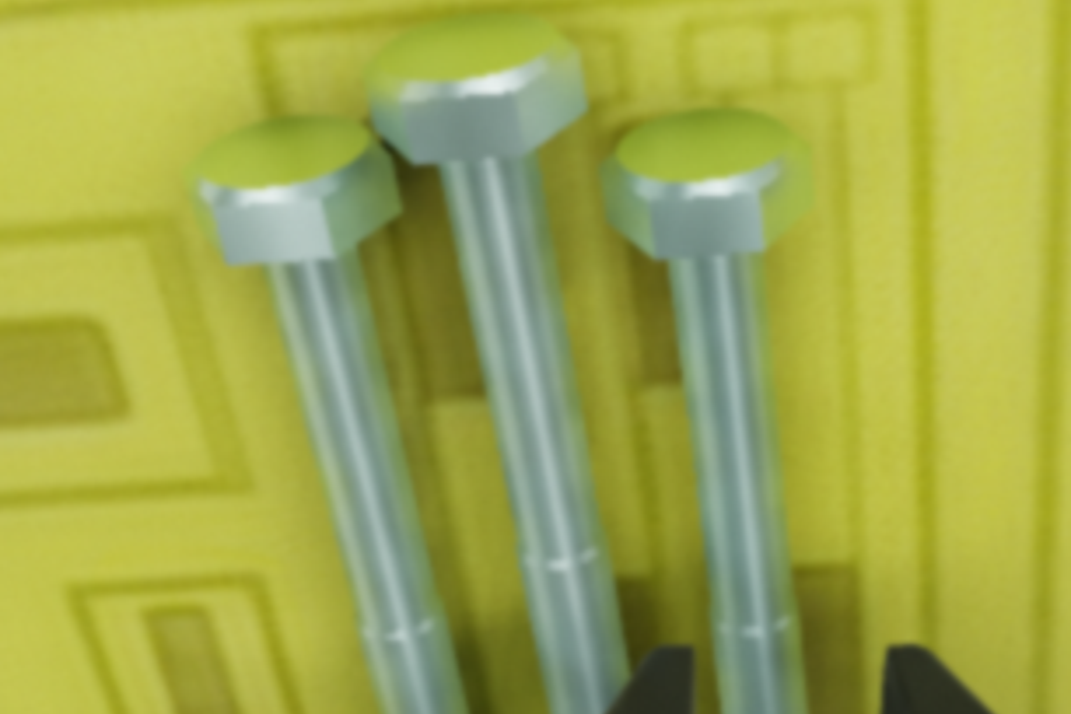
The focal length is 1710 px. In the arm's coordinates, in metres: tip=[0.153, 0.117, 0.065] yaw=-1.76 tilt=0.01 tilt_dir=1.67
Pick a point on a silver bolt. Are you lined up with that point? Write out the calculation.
Silver bolt: at (418, 99)
Spot straight below the gripper: (782, 585)
Error right in the picture ≈ -0.025 m
Error up in the picture ≈ 0.043 m
Picture right, in the arm's axes = (cos(yaw), sin(yaw)) = (cos(-1.76), sin(-1.76)) = (-0.188, -0.982)
Picture up, in the arm's axes = (-sin(yaw), cos(yaw)) = (0.982, -0.188)
Move = error right × picture right + error up × picture up = -0.025 × (-0.188, -0.982) + 0.043 × (0.982, -0.188) = (0.047, 0.016) m
New position = tip + move = (0.153, 0.117) + (0.047, 0.016) = (0.200, 0.133) m
Length of the move = √(0.047² + 0.016²) = 0.050 m
Lined up (within 0.02 m)? 0.050 ≥ 0.02, so no
